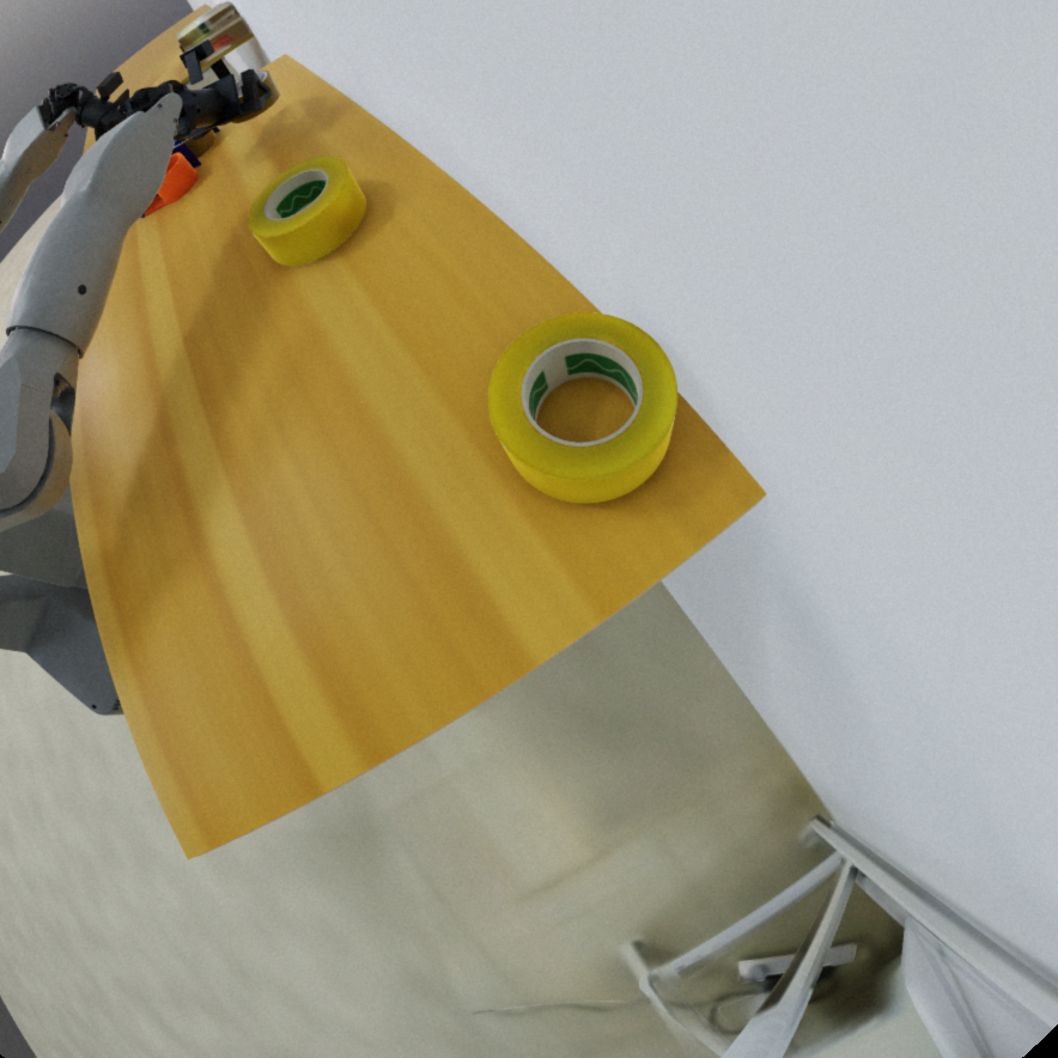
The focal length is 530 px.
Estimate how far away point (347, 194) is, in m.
0.485
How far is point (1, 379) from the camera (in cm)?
30.3
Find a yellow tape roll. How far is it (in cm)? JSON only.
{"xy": [626, 354], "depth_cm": 35.1}
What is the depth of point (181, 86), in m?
0.446
